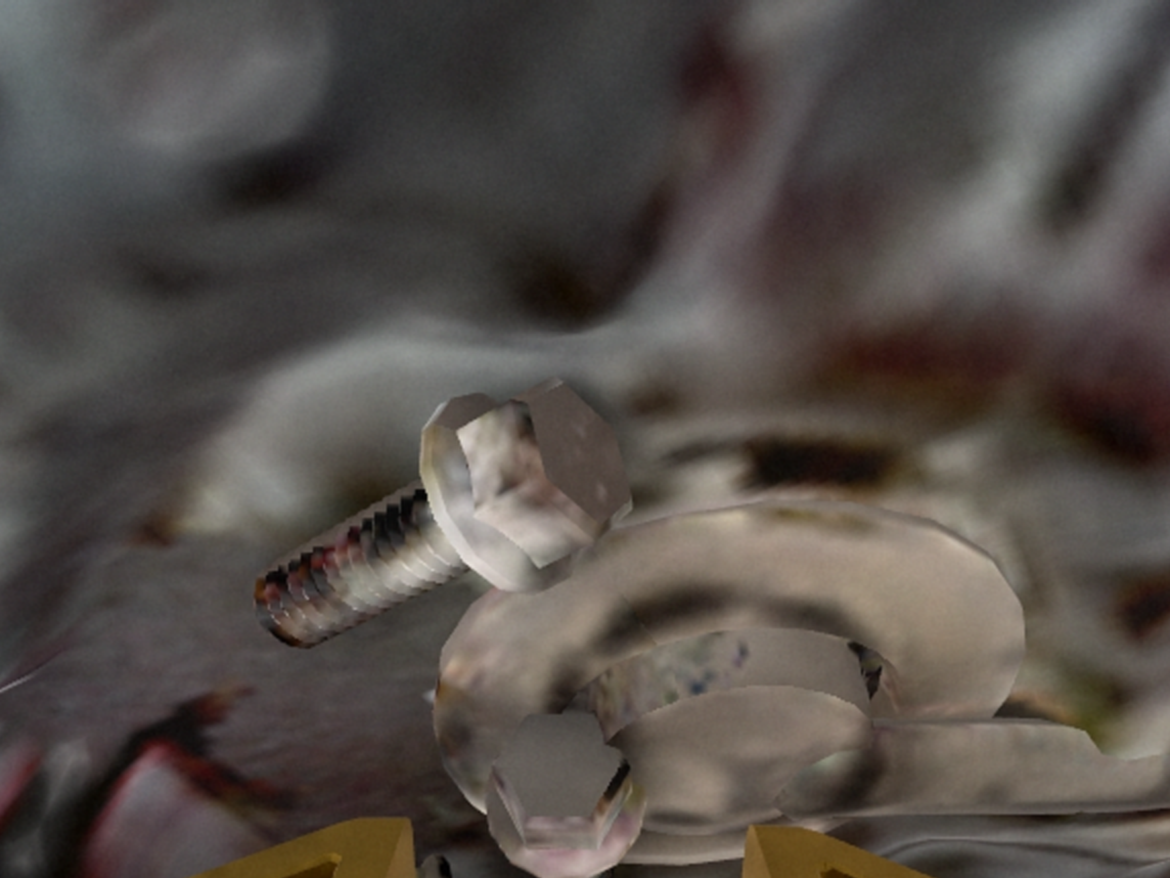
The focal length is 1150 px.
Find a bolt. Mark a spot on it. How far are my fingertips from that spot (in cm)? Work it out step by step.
Where the fingertips would meet: pixel (579, 857), depth ≈ 9.4 cm
Bolt: pixel (545, 774), depth ≈ 9.1 cm
Forward = object depth - fingertip depth = 9.1 - 9.4 = -0.3 cm
Right of the fingertips ≈ -0.3 cm
Down from the fingertips ≈ -0.8 cm
Total distance = sqrt(forward^2 + right^2 + down^2) = sqrt((-0.3)^2 + (-0.3)^2 + (-0.8)^2) = 0.9 cm
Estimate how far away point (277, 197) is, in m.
0.054
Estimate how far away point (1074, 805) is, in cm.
10.5
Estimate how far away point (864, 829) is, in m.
0.118
